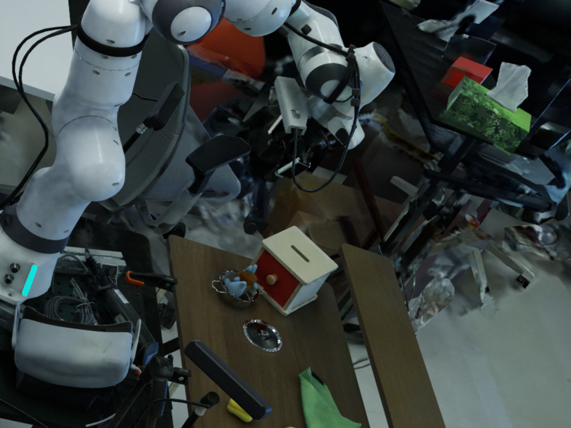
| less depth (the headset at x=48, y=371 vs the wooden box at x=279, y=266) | The headset |
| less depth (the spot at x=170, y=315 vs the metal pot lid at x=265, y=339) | The metal pot lid at x=265, y=339 |
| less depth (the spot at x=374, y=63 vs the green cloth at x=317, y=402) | The spot at x=374, y=63 |
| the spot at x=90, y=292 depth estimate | 2.52 m |
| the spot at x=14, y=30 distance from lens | 2.71 m |
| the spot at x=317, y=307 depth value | 3.01 m |
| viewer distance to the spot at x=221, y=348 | 2.71 m |
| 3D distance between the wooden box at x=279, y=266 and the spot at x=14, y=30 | 0.79 m |
